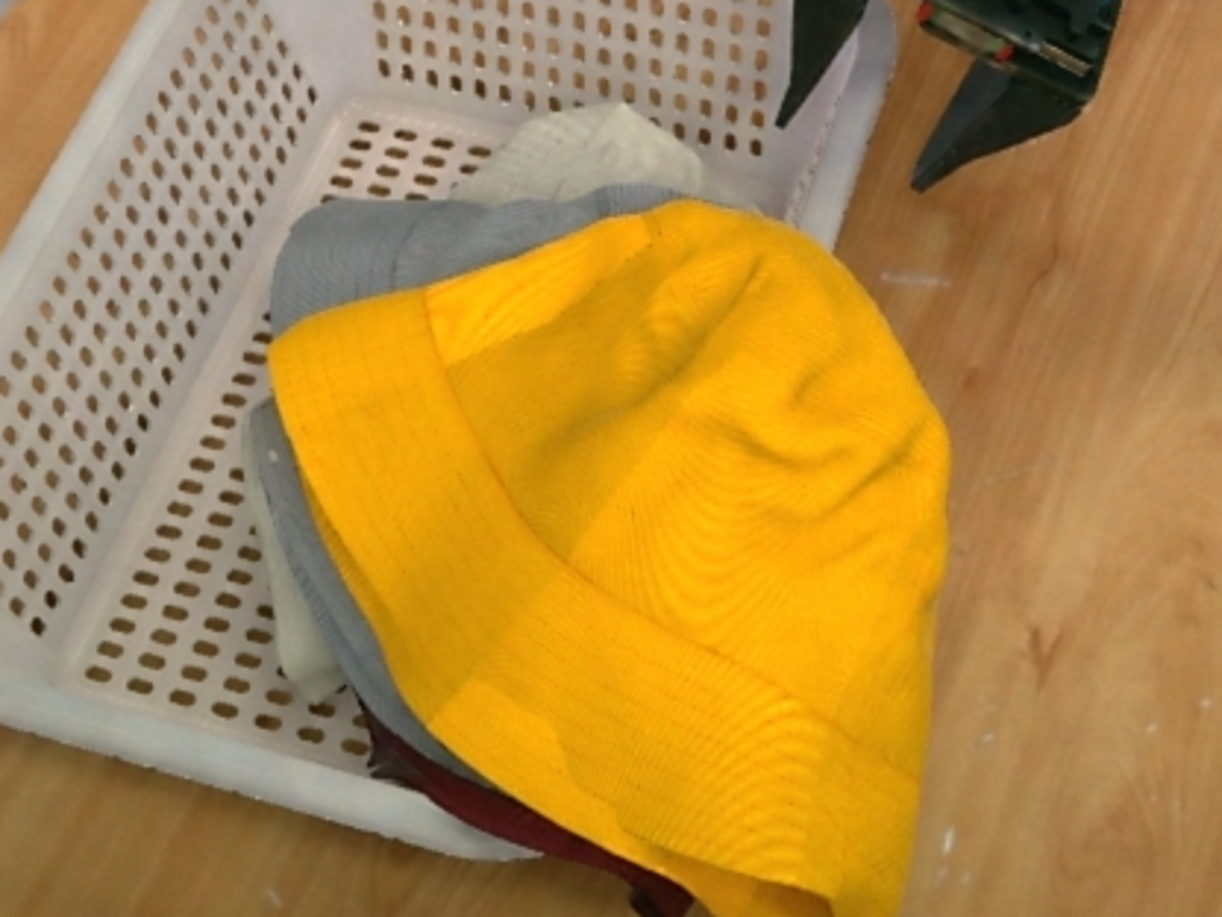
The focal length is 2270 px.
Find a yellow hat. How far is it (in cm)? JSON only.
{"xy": [559, 506], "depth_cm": 66.9}
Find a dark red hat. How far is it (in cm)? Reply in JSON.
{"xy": [656, 906], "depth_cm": 63.6}
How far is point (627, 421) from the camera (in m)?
0.67
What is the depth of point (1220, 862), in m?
0.73
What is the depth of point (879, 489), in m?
0.66
